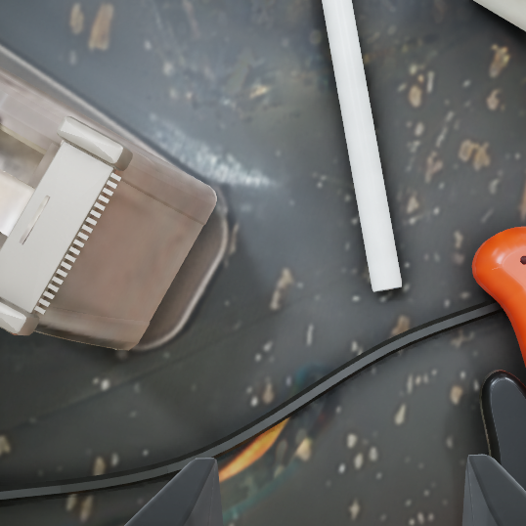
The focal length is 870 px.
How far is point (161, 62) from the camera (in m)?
0.31
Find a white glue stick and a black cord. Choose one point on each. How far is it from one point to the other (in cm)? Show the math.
White glue stick: pixel (355, 82), depth ≈ 30.1 cm
Black cord: pixel (390, 345), depth ≈ 29.8 cm
Gap in the image plane ≈ 9.1 cm
Depth gap = 30.1 − 29.8 = 0.3 cm
Straight-line distance = √(gap in the image plane² + depth gap²) = √(9.1² + 0.3²) = 9.1 cm
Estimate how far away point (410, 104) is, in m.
0.31
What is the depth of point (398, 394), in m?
0.30
